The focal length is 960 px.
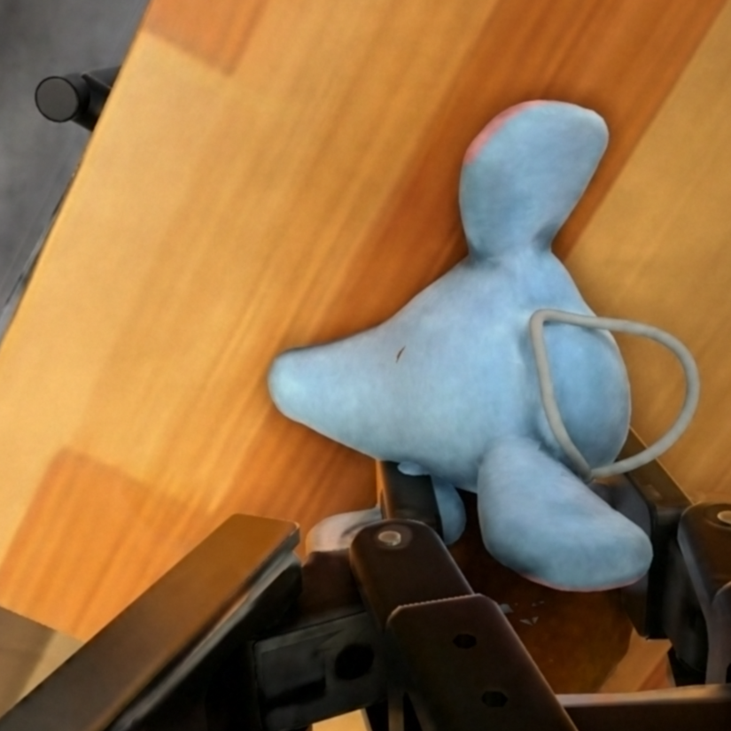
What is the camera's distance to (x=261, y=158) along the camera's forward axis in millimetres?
152

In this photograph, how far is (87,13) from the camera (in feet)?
2.226

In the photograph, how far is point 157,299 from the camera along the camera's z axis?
0.522 ft

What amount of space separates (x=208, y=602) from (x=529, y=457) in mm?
49

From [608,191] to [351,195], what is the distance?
0.136ft

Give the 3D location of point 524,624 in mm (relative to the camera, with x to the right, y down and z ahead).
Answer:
(24, 39, 143)

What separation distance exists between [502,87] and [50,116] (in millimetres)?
182

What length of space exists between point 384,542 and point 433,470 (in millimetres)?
27

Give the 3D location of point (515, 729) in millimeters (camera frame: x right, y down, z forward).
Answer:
(13, 31, 83)

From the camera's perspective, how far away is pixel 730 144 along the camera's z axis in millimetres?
156

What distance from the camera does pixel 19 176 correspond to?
713mm

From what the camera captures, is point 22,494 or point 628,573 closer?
point 628,573

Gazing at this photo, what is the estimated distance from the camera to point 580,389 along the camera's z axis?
0.438 ft

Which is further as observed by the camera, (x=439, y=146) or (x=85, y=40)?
(x=85, y=40)

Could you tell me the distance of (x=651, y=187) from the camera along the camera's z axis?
157 millimetres

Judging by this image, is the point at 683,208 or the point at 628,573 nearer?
the point at 628,573

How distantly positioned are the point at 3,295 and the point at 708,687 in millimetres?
722

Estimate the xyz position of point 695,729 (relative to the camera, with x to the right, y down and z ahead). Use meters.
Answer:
(0.032, 0.035, 0.093)

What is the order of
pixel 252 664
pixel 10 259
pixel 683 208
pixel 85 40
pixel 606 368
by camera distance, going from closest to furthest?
1. pixel 252 664
2. pixel 606 368
3. pixel 683 208
4. pixel 85 40
5. pixel 10 259

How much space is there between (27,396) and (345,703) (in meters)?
0.079

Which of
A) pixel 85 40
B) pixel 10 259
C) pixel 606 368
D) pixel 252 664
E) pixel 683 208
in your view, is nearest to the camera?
pixel 252 664

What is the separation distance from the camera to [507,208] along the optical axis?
0.453 ft

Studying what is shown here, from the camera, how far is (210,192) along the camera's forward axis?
15.4 cm
